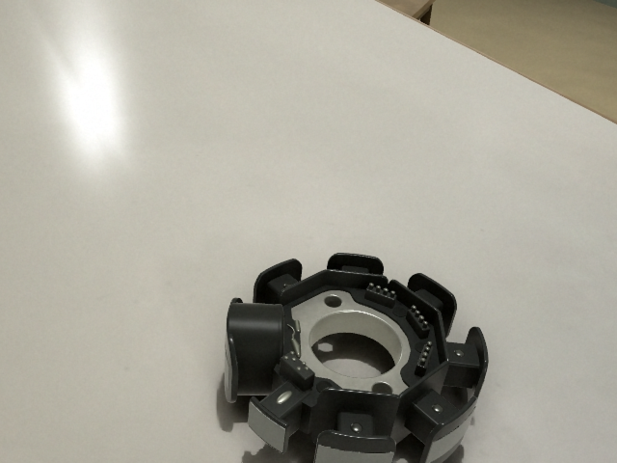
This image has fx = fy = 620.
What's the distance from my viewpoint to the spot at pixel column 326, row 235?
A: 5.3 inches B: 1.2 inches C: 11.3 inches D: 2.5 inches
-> C
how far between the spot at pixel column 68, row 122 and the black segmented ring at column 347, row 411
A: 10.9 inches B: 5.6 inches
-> A
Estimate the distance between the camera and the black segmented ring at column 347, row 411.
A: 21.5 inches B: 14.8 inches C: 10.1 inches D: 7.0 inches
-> D
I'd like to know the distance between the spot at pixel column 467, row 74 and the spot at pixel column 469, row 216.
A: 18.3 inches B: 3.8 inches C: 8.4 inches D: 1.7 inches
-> C
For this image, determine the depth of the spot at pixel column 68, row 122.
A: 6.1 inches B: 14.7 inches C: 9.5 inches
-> B
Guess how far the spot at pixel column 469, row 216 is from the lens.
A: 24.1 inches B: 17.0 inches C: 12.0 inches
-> C
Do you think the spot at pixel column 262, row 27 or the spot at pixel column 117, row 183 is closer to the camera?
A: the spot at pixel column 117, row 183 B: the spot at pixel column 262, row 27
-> A
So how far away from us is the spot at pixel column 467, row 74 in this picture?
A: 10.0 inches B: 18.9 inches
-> B
